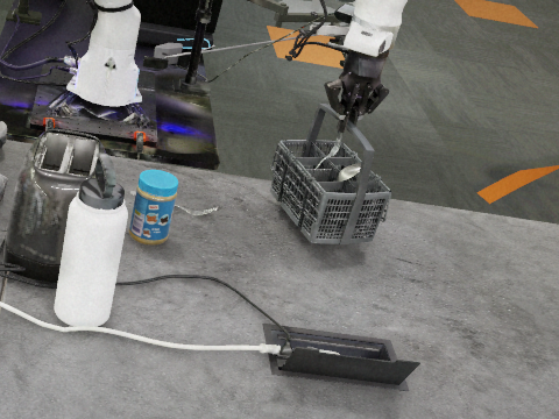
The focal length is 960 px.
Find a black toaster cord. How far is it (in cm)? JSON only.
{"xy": [287, 352], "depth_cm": 158.7}
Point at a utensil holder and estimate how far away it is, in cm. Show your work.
Pixel: (303, 185)
Endpoints: (297, 139), (374, 236)
Span in pixels = sqrt((374 - 297)**2 + (236 - 139)**2) = 124 px
True span ~ 25.9 cm
Depth = focal length * true span / span in pixels = 960 * 25.9 / 124 = 200.5 cm
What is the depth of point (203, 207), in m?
1.959
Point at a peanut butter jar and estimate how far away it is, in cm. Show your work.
Pixel: (156, 232)
Endpoints: (131, 213), (171, 220)
Span in pixels = sqrt((171 - 131)**2 + (220 - 213)**2) = 41 px
True span ~ 7.4 cm
Depth = focal length * true span / span in pixels = 960 * 7.4 / 41 = 173.3 cm
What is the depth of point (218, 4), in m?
2.813
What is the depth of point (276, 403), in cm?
145.8
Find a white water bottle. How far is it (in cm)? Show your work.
Pixel: (86, 235)
Endpoints: (61, 256), (118, 266)
Span in pixels = sqrt((118 - 61)**2 + (266 - 256)**2) = 58 px
True span ~ 9.0 cm
Depth = focal length * true span / span in pixels = 960 * 9.0 / 58 = 149.0 cm
